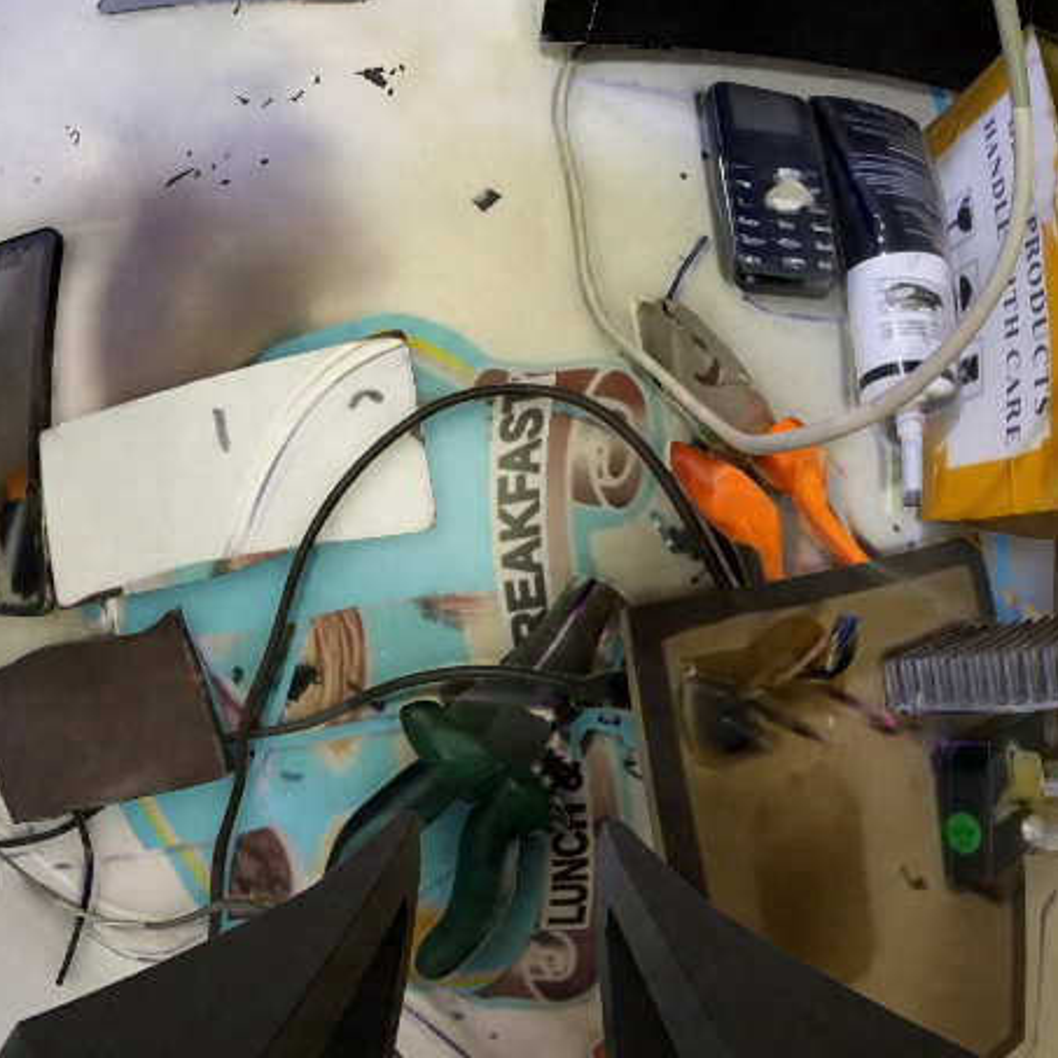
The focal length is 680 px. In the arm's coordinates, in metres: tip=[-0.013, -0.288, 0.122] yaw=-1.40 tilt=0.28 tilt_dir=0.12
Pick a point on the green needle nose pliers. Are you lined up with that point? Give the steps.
Green needle nose pliers: at (482, 748)
Where the gripper would land: (509, 687)
Offset right in the picture ≈ -0.009 m
Offset up in the picture ≈ -0.022 m
Picture right, in the arm's axes = (cos(yaw), sin(yaw)) = (cos(-1.40), sin(-1.40)) = (0.170, -0.985)
Picture up, in the arm's axes = (-sin(yaw), cos(yaw)) = (0.985, 0.170)
Move = offset right × picture right + offset up × picture up = -0.009 × (0.170, -0.985) + (-0.022) × (0.985, 0.170) = (-0.023, 0.005) m
Goal = tip + move = (-0.013, -0.288) + (-0.023, 0.005) = (-0.036, -0.283) m
Length of the move = √((-0.023)² + 0.005²) = 0.024 m
Lined up (within 0.02 m)? 0.024 ≥ 0.02, so no
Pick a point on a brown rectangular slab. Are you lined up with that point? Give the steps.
Brown rectangular slab: at (64, 704)
Where the gripper would land: (509, 687)
Offset right in the picture ≈ -0.174 m
Offset up in the picture ≈ -0.026 m
Picture right, in the arm's axes = (cos(yaw), sin(yaw)) = (cos(-1.40), sin(-1.40)) = (0.170, -0.985)
Picture up, in the arm's axes = (-sin(yaw), cos(yaw)) = (0.985, 0.170)
Move = offset right × picture right + offset up × picture up = -0.174 × (0.170, -0.985) + (-0.026) × (0.985, 0.170) = (-0.055, 0.167) m
Goal = tip + move = (-0.013, -0.288) + (-0.055, 0.167) = (-0.068, -0.121) m
Length of the move = √((-0.055)² + 0.167²) = 0.176 m
Lined up (within 0.02 m)? 0.176 ≥ 0.02, so no
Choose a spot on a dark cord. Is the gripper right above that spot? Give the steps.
Dark cord: at (615, 423)
Where the gripper would land: (509, 687)
Offset right in the picture ≈ 0.033 m
Offset up in the picture ≈ 0.090 m
Picture right, in the arm's axes = (cos(yaw), sin(yaw)) = (cos(-1.40), sin(-1.40)) = (0.170, -0.985)
Picture up, in the arm's axes = (-sin(yaw), cos(yaw)) = (0.985, 0.170)
Move = offset right × picture right + offset up × picture up = 0.033 × (0.170, -0.985) + 0.090 × (0.985, 0.170) = (0.094, -0.017) m
Goal = tip + move = (-0.013, -0.288) + (0.094, -0.017) = (0.081, -0.305) m
Length of the move = √(0.094² + (-0.017)²) = 0.096 m
Lined up (within 0.02 m)? 0.096 ≥ 0.02, so no
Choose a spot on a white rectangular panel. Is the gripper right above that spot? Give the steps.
White rectangular panel: at (199, 486)
Where the gripper would land: (509, 687)
Offset right in the picture ≈ -0.114 m
Offset up in the picture ≈ 0.062 m
Picture right, in the arm's axes = (cos(yaw), sin(yaw)) = (cos(-1.40), sin(-1.40)) = (0.170, -0.985)
Picture up, in the arm's axes = (-sin(yaw), cos(yaw)) = (0.985, 0.170)
Move = offset right × picture right + offset up × picture up = -0.114 × (0.170, -0.985) + 0.062 × (0.985, 0.170) = (0.042, 0.123) m
Goal = tip + move = (-0.013, -0.288) + (0.042, 0.123) = (0.029, -0.165) m
Length of the move = √(0.042² + 0.123²) = 0.130 m
Lined up (within 0.02 m)? 0.130 ≥ 0.02, so no
